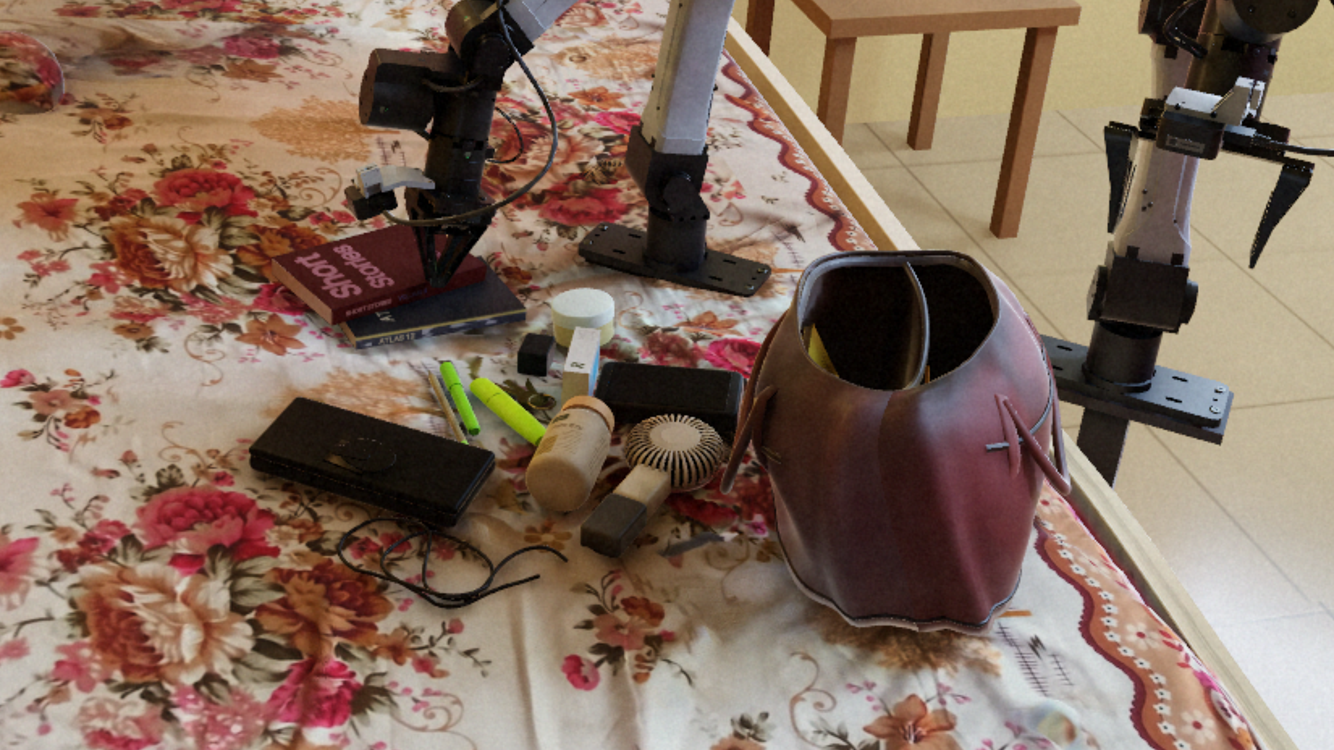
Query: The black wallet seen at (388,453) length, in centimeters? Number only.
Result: 19
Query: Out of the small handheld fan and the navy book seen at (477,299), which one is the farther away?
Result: navy book
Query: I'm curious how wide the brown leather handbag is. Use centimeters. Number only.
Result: 24
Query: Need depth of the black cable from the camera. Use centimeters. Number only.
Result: 135
